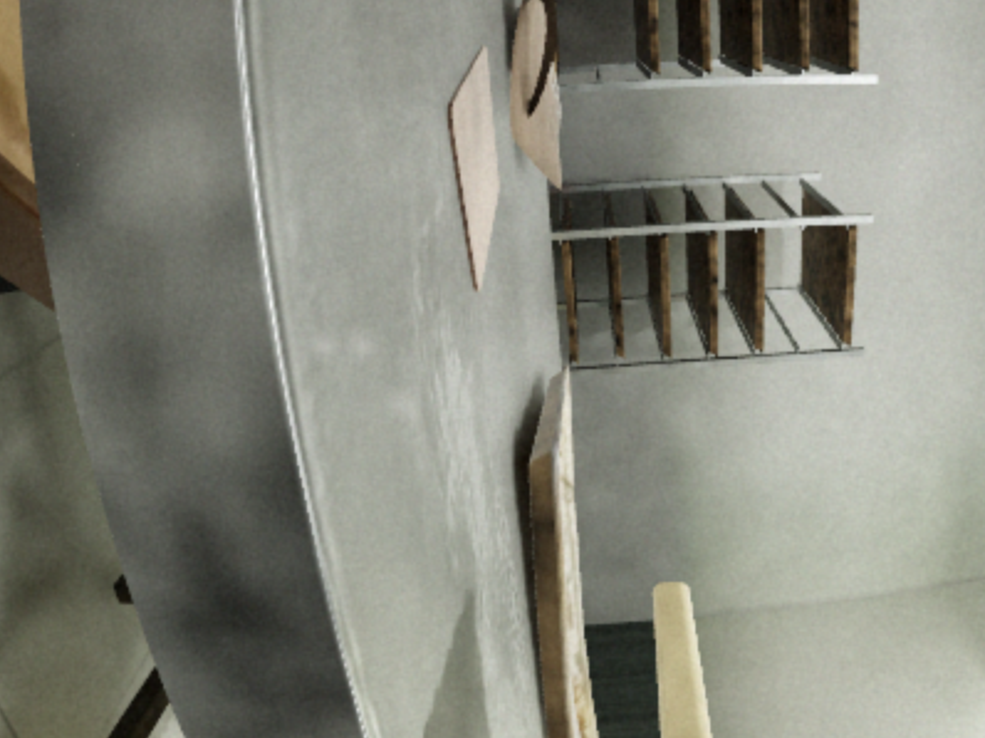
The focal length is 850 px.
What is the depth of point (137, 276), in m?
0.123
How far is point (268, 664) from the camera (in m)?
0.145
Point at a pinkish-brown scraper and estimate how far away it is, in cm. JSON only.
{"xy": [466, 162], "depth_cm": 34.2}
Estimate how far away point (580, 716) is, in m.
0.836
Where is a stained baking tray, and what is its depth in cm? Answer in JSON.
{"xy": [553, 474], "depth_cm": 47.0}
